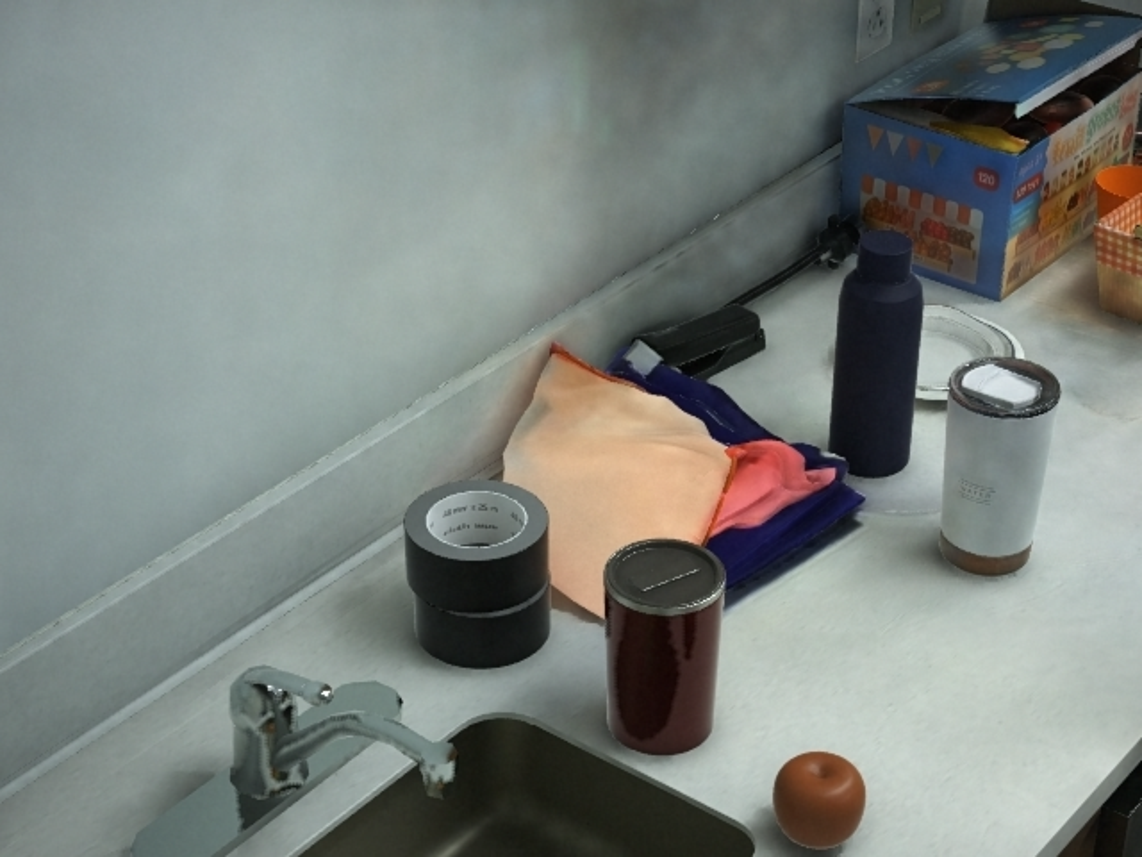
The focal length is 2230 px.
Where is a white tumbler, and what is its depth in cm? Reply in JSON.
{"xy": [1001, 472], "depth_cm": 177.3}
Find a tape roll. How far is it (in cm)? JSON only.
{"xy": [452, 632], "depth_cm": 171.6}
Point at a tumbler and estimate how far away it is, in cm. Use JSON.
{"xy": [641, 657], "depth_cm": 159.5}
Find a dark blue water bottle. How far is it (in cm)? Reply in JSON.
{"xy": [857, 418], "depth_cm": 192.9}
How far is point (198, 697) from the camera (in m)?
1.701
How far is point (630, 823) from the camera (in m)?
1.713
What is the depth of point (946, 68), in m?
2.265
